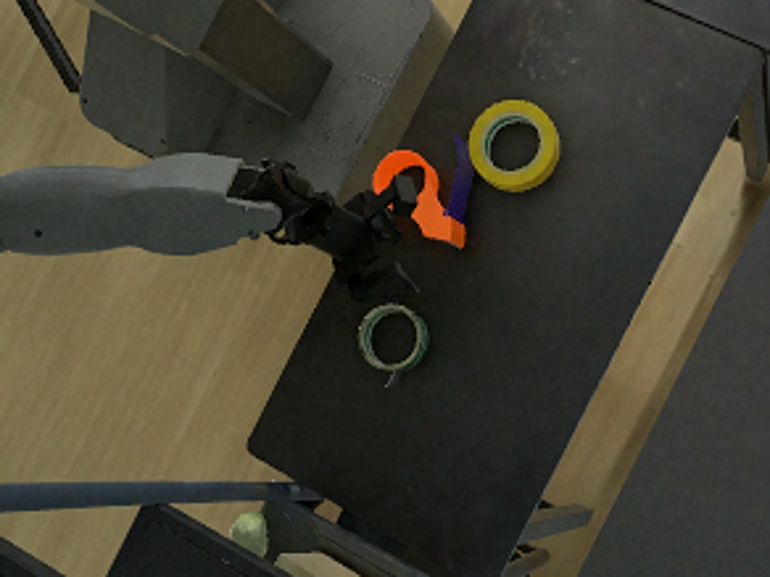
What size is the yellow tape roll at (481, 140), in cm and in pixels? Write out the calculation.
True size ≈ 12.2 cm
Edge pixels: (482, 113), (545, 176)
Size in the image = √((545 − 482)² + (176 − 113)²) = 89 px
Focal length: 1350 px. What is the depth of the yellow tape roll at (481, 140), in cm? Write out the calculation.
Depth = focal length × true size / size in the image = 1350 × 12.2 / 89 = 185.1 cm
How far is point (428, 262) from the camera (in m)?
1.839
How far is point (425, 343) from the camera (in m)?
1.812
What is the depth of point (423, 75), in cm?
250.6
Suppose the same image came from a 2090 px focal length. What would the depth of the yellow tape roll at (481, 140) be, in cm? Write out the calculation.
Depth = focal length × true size / size in the image = 2090 × 12.2 / 89 = 286.5 cm
